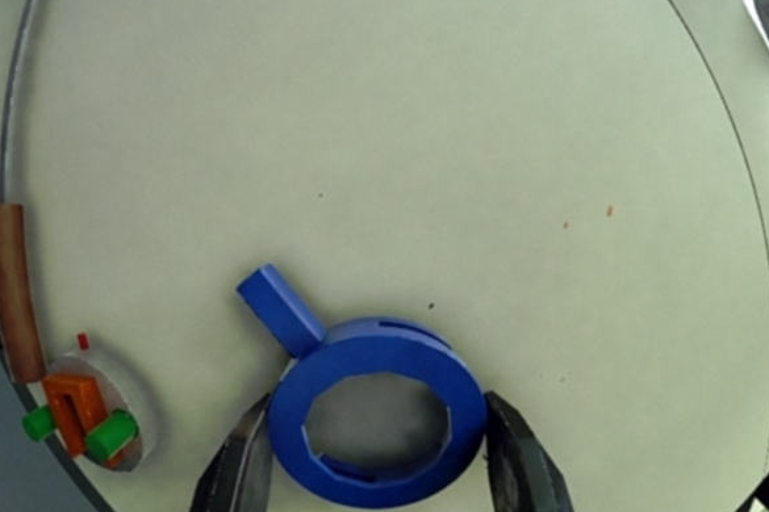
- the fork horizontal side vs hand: left
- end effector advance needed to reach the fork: 11 millimeters
